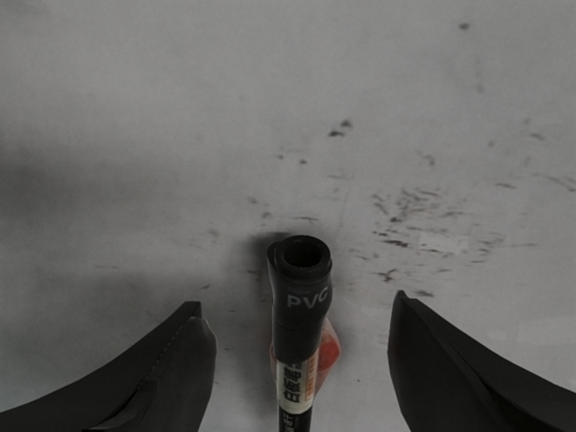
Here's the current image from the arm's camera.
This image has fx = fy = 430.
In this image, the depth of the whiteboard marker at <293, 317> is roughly 13.5 centimeters.
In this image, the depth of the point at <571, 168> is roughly 13.6 centimeters.
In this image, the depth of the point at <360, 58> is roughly 11.6 centimeters.
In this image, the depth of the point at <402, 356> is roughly 10.6 centimeters.
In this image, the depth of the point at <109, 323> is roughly 18.4 centimeters.
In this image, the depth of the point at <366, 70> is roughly 11.8 centimeters.
